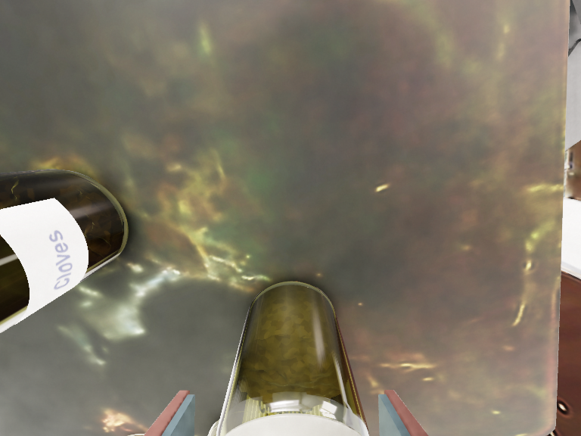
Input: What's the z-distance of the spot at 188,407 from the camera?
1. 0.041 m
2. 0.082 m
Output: 2.
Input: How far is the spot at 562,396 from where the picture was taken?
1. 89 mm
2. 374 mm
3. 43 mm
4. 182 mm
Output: 2.
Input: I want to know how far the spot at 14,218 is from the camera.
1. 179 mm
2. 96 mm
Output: 2.
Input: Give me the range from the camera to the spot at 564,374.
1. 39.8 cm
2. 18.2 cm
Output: 1.
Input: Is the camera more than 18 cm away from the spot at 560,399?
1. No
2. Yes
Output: 2.
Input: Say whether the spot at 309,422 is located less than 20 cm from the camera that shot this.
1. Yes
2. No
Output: 1.
